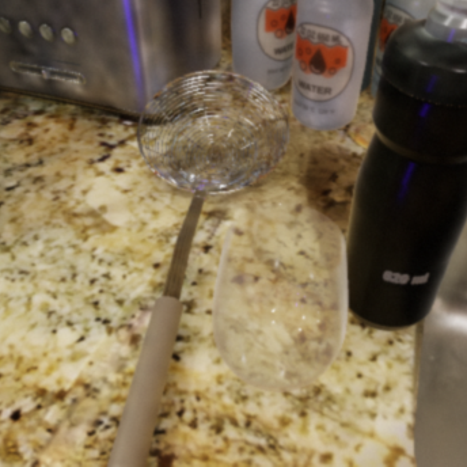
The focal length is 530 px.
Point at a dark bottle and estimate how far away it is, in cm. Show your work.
Location: (410, 185)
Opposite edges: (353, 193), (466, 219)
Size in pixels = sqrt((466 - 353)**2 + (219 - 193)**2) = 116 px
Actual size ~ 6.8 cm
Distance from the camera = focal length * actual size / size in pixels = 530 * 6.8 / 116 = 31.1 cm
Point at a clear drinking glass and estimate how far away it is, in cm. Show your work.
Location: (268, 340)
Opposite edges: (279, 203), (279, 392)
Size in pixels = 392 - 203 = 189 px
Actual size ~ 11.0 cm
Distance from the camera = focal length * actual size / size in pixels = 530 * 11.0 / 189 = 30.8 cm
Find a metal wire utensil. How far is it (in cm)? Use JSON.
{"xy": [140, 437], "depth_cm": 29.2}
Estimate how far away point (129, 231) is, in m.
0.442
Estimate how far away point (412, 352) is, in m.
0.366
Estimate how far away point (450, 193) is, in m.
0.290
